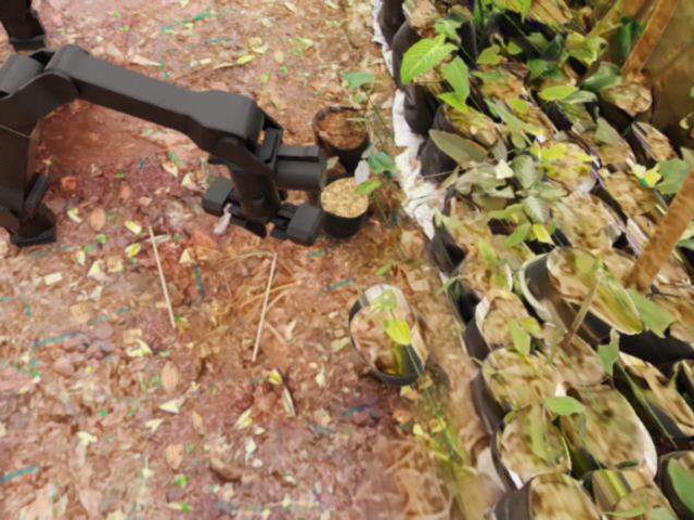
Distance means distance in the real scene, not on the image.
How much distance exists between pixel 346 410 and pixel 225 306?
11.30 inches

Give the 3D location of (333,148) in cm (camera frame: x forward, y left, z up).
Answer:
(92.1, 2.6, 21.6)

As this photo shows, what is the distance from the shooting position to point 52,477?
722 mm

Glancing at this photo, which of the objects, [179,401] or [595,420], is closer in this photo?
[595,420]

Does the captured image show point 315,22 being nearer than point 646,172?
No

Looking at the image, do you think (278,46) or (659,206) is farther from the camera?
(278,46)

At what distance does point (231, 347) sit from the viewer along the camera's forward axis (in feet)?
2.763

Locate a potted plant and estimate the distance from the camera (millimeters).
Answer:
(513, 372), 724 millimeters

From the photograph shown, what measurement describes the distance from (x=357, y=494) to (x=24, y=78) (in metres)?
0.734

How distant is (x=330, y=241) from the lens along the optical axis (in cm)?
95.7

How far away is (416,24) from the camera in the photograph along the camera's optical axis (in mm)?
997

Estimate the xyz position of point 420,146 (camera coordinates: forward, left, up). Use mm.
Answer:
(1042, -162, 251)

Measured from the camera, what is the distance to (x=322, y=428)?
80.7cm

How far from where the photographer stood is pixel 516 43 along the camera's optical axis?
3.523 ft

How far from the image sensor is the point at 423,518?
29.74 inches

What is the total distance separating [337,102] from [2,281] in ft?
2.467

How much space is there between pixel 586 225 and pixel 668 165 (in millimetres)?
191

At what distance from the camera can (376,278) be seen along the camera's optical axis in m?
0.915
